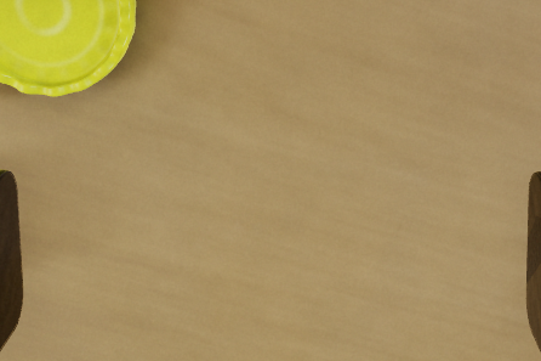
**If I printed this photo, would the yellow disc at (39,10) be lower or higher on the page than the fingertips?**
Higher.

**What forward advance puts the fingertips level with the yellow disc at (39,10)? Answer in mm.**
39 mm.

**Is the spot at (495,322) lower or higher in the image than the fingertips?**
Lower.

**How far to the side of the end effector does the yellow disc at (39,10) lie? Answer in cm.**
4.4 cm left.

